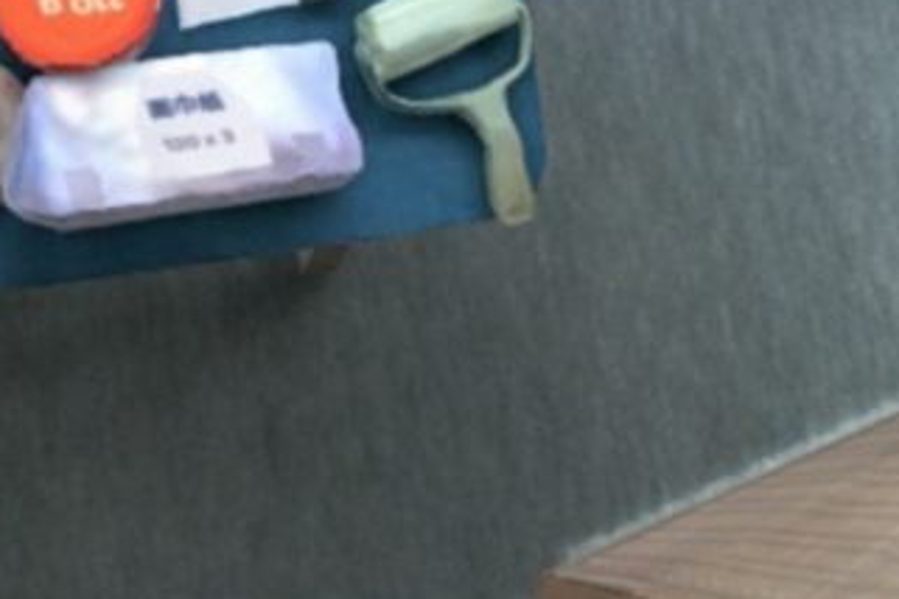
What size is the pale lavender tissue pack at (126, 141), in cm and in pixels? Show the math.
Physical size ~ 23.2 cm
Edges: (6, 160), (343, 108)
Size in pixels = sqrt((343 - 6)**2 + (160 - 108)**2) = 341 px
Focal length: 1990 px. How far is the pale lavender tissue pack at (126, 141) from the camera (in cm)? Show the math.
Distance from the camera = focal length * physical size / size in pixels = 1990 * 23.2 / 341 = 135.4 cm
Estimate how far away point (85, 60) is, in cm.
133.8
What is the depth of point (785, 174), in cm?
223.4
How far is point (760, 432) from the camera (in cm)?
217.5
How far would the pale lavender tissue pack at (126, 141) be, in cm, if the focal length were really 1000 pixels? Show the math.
Distance from the camera = focal length * physical size / size in pixels = 1000 * 23.2 / 341 = 68.0 cm
